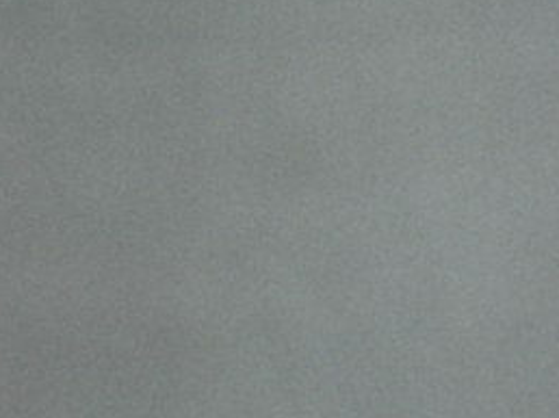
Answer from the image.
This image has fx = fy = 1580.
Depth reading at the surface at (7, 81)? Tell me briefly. Somewhere near 0.066 m.
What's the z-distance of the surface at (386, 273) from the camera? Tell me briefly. Depth: 0.072 m.
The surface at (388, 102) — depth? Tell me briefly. Roughly 0.068 m from the viewpoint.
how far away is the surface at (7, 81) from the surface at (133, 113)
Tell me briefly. Approximately 0.005 m.
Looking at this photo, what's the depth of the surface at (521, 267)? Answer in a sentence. It's roughly 0.072 m from the lens.
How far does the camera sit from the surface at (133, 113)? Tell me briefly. Roughly 0.067 m from the viewpoint.
